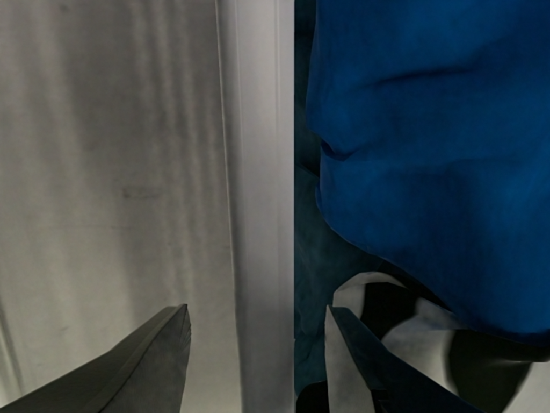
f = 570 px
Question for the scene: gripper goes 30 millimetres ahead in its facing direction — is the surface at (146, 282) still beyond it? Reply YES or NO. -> YES.
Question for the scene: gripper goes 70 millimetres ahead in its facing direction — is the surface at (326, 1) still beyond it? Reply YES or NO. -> NO.
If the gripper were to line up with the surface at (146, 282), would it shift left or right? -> Left.
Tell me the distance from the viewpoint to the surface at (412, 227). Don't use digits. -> One hundred thirty-eight millimetres.
